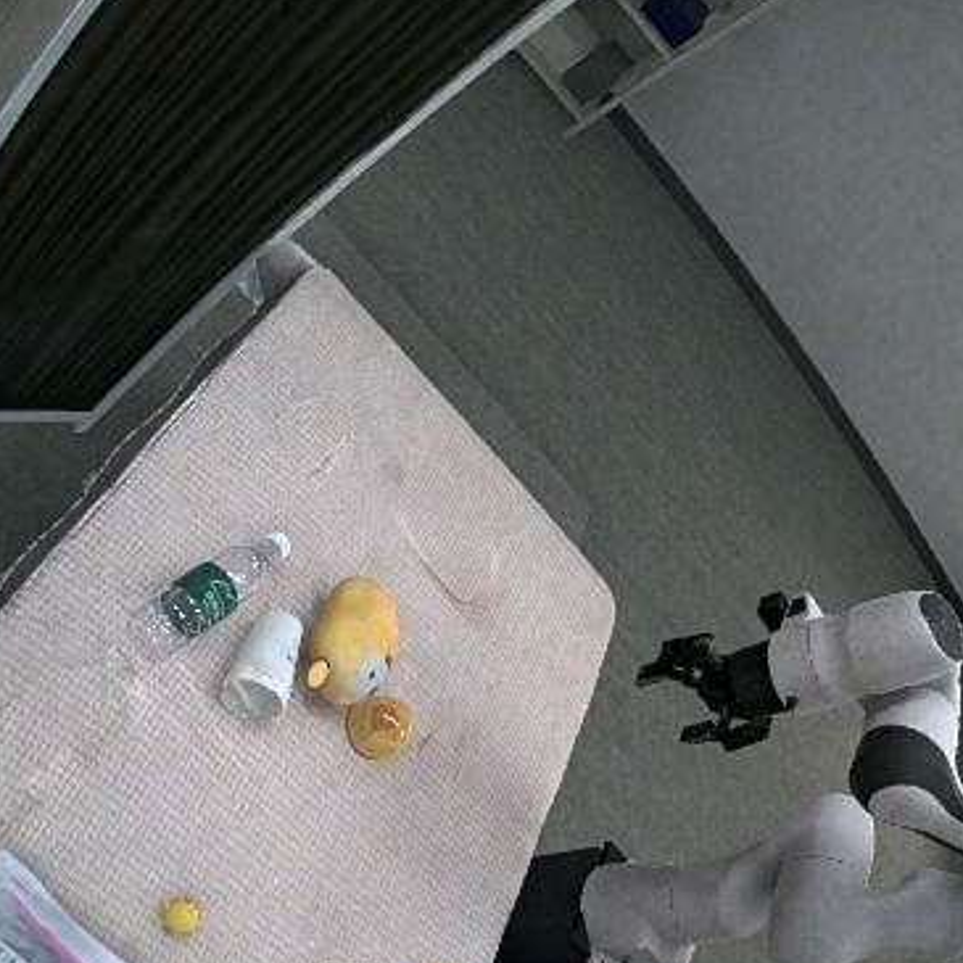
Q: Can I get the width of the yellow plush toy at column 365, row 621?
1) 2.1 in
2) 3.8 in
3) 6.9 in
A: 2) 3.8 in
